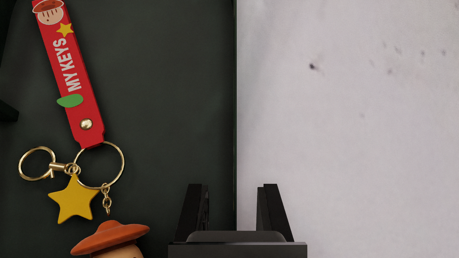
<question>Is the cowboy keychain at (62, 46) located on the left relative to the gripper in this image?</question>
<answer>yes</answer>
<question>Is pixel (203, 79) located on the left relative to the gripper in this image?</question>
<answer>yes</answer>
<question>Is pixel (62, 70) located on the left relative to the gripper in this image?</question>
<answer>yes</answer>
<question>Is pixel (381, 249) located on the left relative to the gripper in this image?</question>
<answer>no</answer>
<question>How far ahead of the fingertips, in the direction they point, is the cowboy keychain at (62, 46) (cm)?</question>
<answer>7.5 cm</answer>
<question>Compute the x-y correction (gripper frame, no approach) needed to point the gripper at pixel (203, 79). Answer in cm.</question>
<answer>left: 1.8 cm, up: 4.8 cm</answer>
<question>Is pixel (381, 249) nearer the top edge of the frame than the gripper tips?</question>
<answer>no</answer>
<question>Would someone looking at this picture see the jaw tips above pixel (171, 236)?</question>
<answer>yes</answer>
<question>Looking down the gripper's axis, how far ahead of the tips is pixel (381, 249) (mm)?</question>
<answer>11 mm</answer>
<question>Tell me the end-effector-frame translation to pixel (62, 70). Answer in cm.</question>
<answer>left: 10.3 cm, up: 5.5 cm, forward: 6.5 cm</answer>
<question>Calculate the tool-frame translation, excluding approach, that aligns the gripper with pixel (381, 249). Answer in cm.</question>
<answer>right: 8.3 cm, down: 3.4 cm</answer>
